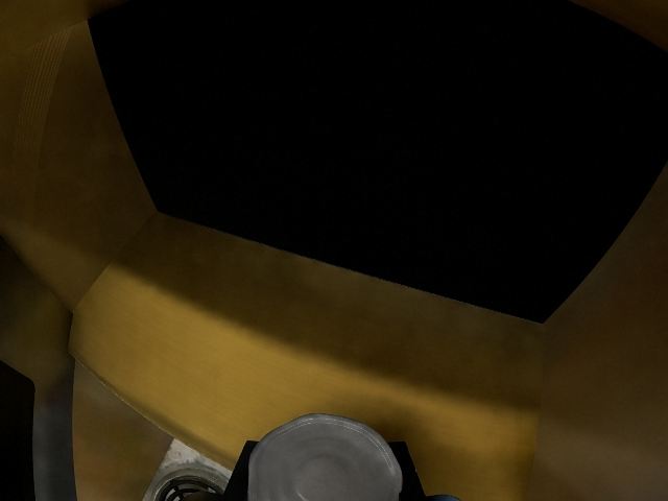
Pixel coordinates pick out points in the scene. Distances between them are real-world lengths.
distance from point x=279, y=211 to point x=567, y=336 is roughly 179 mm
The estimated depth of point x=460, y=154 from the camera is 115 mm.
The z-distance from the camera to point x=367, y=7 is 85 mm.
